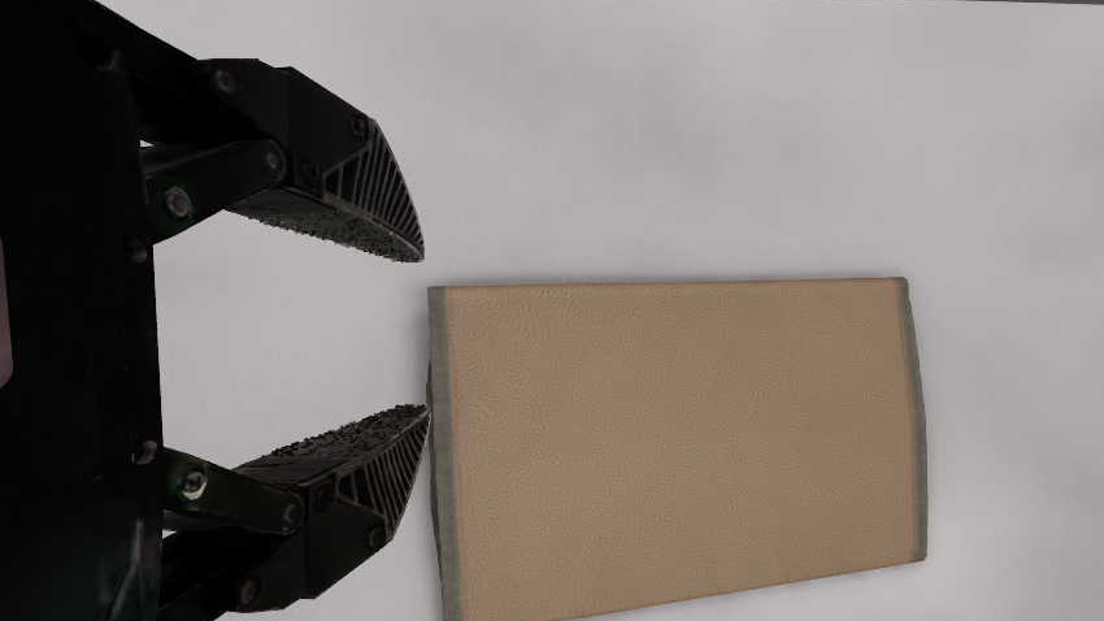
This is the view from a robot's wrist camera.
> Does the brown fabric fit in 10 centimetres of space side to side? Write 1 for yes and 0 for no.
0
> Tell me the distance from the viewpoint to the brown fabric.
34.8 centimetres
> Check the length of the brown fabric.
33.8 centimetres
